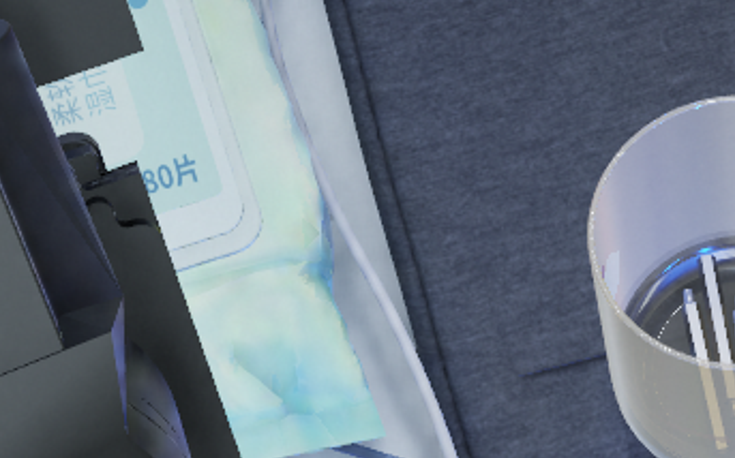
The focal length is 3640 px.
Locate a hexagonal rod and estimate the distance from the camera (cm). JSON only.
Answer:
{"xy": [706, 272], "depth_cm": 101.6}

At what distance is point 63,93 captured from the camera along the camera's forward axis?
1.04 meters

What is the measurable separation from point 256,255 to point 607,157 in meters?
0.11

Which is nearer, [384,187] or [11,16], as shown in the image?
[11,16]

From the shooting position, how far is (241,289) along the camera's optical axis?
3.324 feet

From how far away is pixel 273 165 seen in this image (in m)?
1.03

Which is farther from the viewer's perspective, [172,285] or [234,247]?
[234,247]

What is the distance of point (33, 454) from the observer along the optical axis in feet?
1.88

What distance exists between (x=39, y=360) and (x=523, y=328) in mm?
466

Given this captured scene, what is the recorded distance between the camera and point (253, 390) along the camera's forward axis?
39.85 inches

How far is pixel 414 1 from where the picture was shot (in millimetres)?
1073

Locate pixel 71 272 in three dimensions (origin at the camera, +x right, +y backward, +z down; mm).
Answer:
(-48, -595, 7)

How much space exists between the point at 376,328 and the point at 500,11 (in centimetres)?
10.1

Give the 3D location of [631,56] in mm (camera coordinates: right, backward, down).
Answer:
(77, -1058, -50)

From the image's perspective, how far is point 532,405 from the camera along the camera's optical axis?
1.01m

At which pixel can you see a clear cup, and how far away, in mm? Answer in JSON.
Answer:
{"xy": [731, 172], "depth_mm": 986}

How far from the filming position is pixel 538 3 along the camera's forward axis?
1068 millimetres

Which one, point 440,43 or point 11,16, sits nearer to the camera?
point 11,16

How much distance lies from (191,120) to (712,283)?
0.15 metres
